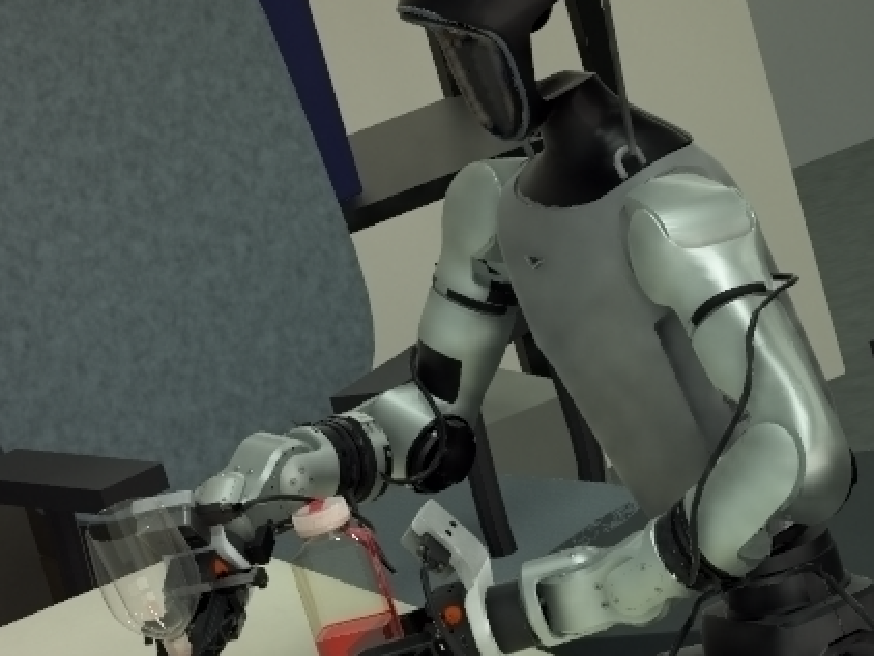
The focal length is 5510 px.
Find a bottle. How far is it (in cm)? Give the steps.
Pixel: (351, 584)
Endpoints: (314, 639), (397, 613)
Apparent size = √((397 - 314)² + (639 - 613)²) = 87 px
Actual size ≈ 6.0 cm
Distance from the camera = focal length · actual size / apparent size = 5510 · 6.0 / 87 = 380.0 cm
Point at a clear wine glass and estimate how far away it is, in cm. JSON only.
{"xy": [160, 572], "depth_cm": 377.0}
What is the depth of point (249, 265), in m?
5.45
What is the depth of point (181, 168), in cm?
542.3
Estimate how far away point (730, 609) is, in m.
3.98
